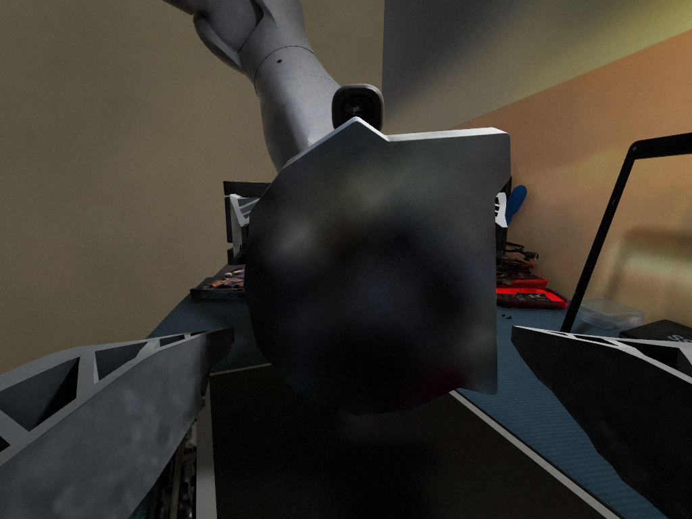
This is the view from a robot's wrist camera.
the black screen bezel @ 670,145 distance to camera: 32 centimeters.
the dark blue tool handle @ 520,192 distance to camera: 66 centimeters.
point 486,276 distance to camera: 10 centimeters.
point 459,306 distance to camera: 10 centimeters.
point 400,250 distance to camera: 10 centimeters.
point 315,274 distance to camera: 10 centimeters.
